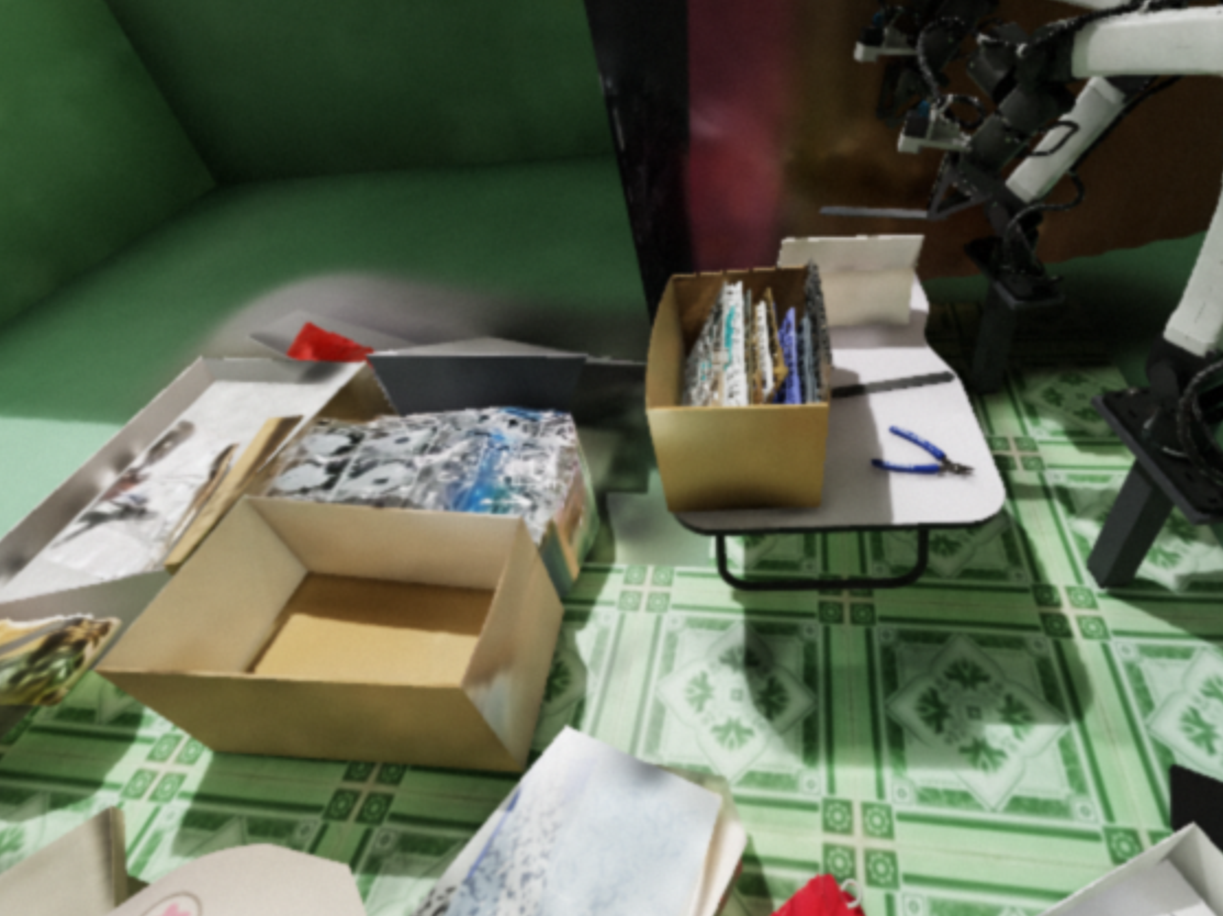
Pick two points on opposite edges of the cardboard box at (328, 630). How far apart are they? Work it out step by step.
True span ~ 33.2 cm
Opposite edges: (319, 757), (338, 503)
Span in the image = sqrt((338 - 319)**2 + (757 - 503)**2) = 255 px
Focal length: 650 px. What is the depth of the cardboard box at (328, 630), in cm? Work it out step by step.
Distance = focal length * true span / span in the image = 650 * 33.2 / 255 = 84.6 cm
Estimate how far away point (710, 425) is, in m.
0.706
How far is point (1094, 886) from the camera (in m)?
0.606
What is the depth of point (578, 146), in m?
2.552
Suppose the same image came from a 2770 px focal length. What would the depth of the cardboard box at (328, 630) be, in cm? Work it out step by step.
Distance = focal length * true span / span in the image = 2770 * 33.2 / 255 = 360.6 cm
